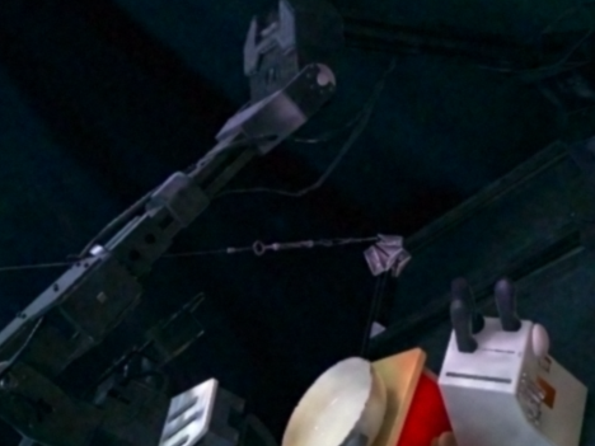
Input: How far is the toy kitchen knife at (462, 331) from me, looking through this camera in cm?
Output: 68.7 centimetres.
Input: What depth does the camera see the white frying pan at (350, 409) at in cm?
Output: 82.7 centimetres.
Input: If I'm looking through this camera, how far away is the spot at (276, 122) in cm?
Output: 63.4 centimetres.
Input: Can you tell how far the spot at (290, 106) is from the camera in cm?
Output: 62.9 centimetres.
Input: Could you estimate how far the spot at (507, 379) is from the camera in cm?
Output: 67.6 centimetres.
